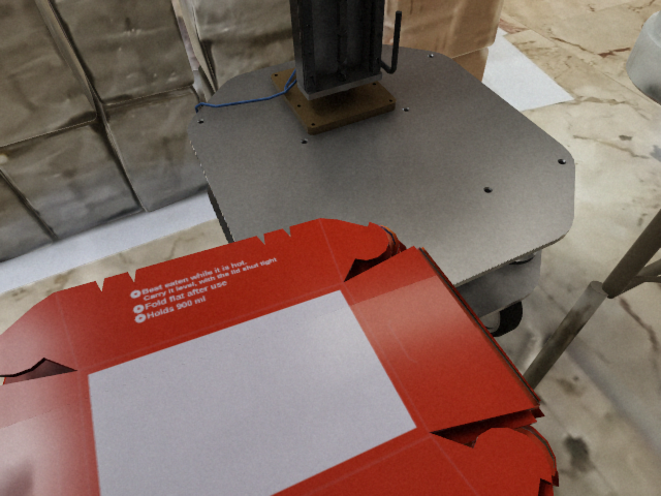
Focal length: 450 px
<question>Guess how far the spot at x=32, y=128 is from the lens.</question>
<answer>94.7 cm</answer>
<question>distance the spot at x=290, y=214 and the white sheets at x=175, y=216</question>
<answer>67.8 cm</answer>
<question>Find how much deeper the spot at x=134, y=212 is than the spot at x=290, y=214 in this image.</question>
<answer>57.9 cm</answer>
<question>How far does the spot at x=572, y=162 lie from the point of view of this shot?</question>
<answer>69.2 cm</answer>
<question>How far into the scene is the white sheets at x=175, y=216, counting from the camera?</question>
<answer>121.1 cm</answer>
<question>At what distance from the camera does the spot at x=405, y=24 appear?</question>
<answer>104.5 cm</answer>
<question>Checking: how far is the spot at x=22, y=246 from my camera right now?</question>
<answer>111.9 cm</answer>
